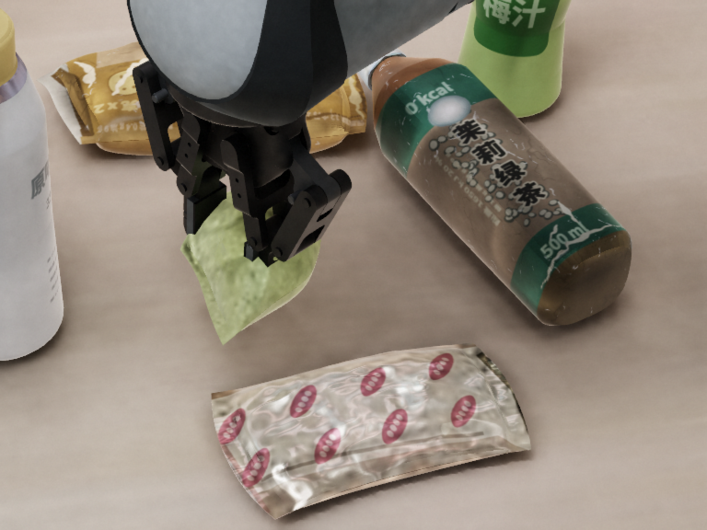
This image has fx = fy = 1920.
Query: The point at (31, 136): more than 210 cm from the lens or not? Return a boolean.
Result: False
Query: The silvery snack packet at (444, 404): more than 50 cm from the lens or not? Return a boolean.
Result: True
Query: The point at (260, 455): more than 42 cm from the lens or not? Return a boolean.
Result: True
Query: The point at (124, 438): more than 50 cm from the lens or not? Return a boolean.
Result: True
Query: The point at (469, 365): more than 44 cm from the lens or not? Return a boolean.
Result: True
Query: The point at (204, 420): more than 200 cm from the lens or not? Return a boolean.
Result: False
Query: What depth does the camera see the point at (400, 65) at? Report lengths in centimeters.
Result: ~113.7 cm.
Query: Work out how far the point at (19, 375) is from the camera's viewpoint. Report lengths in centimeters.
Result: ~102.4 cm.
